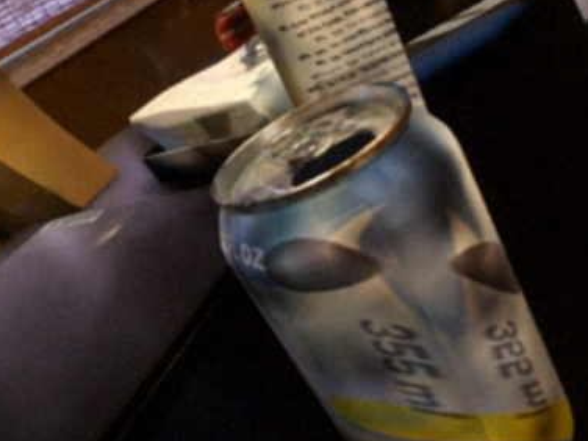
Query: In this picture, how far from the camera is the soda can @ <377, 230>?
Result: About 4.6 inches
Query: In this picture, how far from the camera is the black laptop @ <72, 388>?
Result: About 11.2 inches
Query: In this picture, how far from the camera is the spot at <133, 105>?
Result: About 67.3 inches
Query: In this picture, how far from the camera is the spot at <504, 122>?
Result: About 14.1 inches
